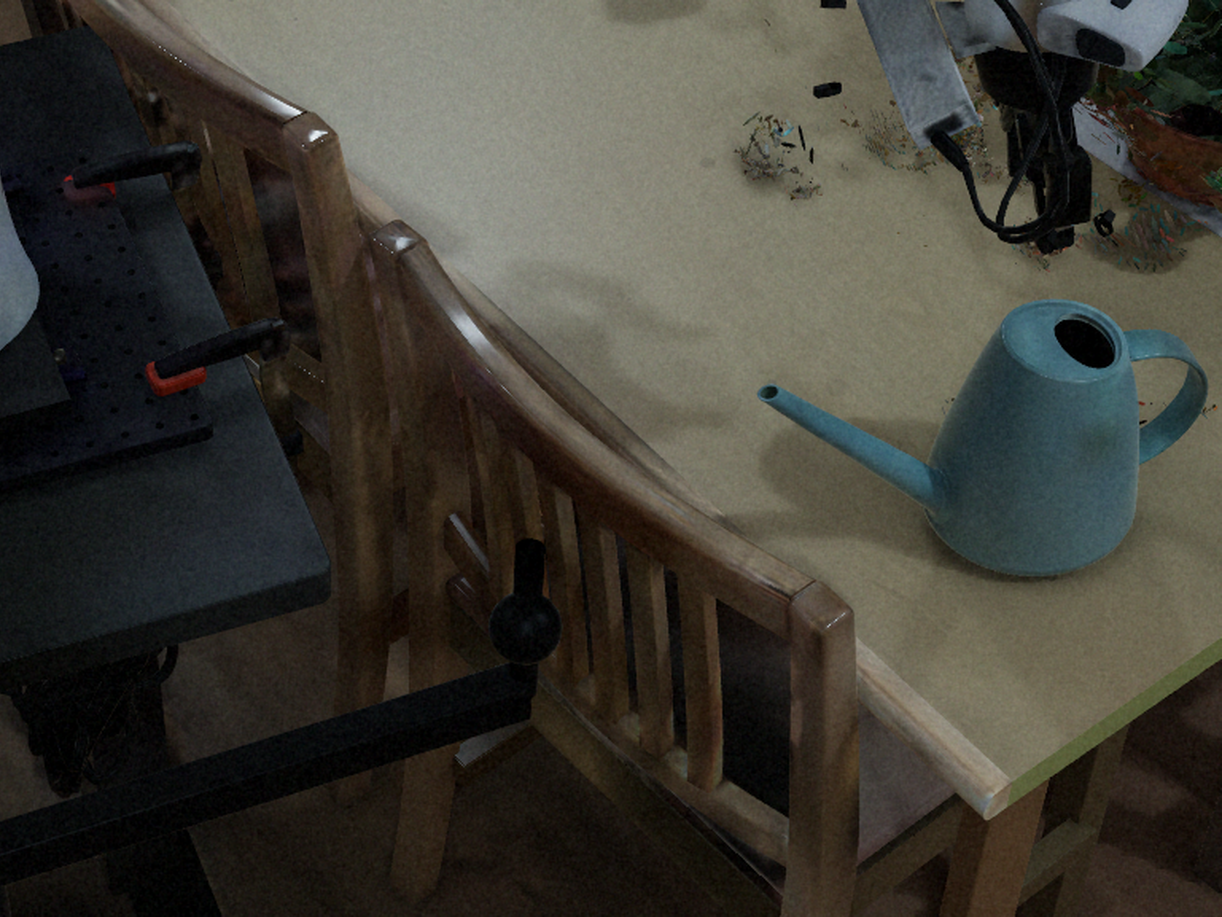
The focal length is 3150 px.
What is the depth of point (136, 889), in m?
2.78
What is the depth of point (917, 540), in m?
2.19
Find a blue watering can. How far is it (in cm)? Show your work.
Pixel: (1063, 465)
Opposite edges: (913, 499), (1069, 299)
Apparent size = sqrt((1069 - 913)**2 + (499 - 299)**2) = 254 px
Actual size ~ 17.0 cm
Depth = focal length * actual size / apparent size = 3150 * 17.0 / 254 = 210.8 cm
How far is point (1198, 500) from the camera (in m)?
2.21
